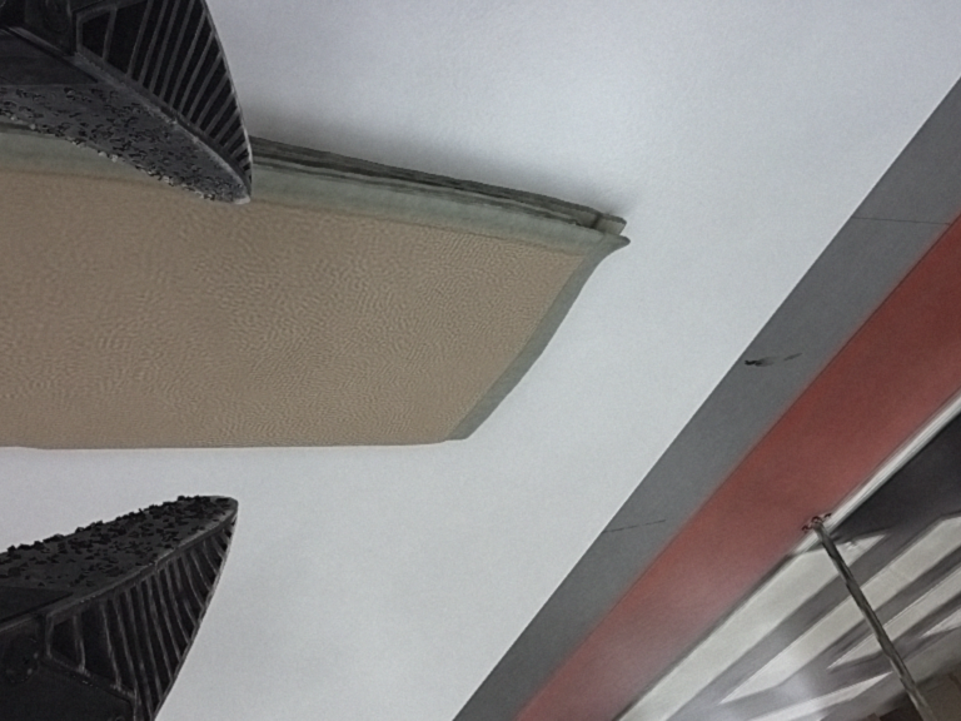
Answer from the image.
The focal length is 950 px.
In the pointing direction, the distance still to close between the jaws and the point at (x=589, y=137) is 183 millimetres.
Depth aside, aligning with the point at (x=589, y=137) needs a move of 55 millimetres right and 89 millimetres up.
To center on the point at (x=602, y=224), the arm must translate right.
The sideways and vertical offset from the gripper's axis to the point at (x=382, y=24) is 3 millimetres left and 106 millimetres up.
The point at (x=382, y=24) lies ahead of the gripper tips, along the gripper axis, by 101 millimetres.
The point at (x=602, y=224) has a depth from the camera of 412 millimetres.
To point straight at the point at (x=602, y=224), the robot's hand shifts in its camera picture up.
